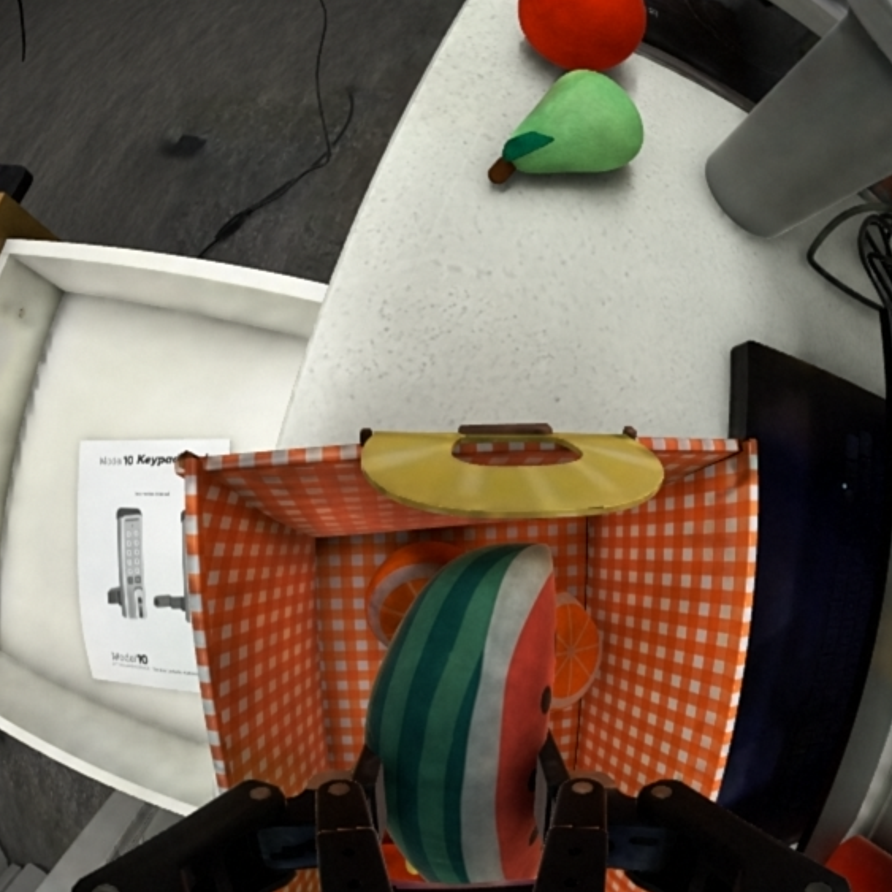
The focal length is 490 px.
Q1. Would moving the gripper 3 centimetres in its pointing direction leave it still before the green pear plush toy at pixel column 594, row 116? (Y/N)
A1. Y

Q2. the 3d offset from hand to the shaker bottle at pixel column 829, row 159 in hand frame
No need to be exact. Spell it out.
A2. right twenty centimetres, then up twenty-six centimetres, then forward one centimetre

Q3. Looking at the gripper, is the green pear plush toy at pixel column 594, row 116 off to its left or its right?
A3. right

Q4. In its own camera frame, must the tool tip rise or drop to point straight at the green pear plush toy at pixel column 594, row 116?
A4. up

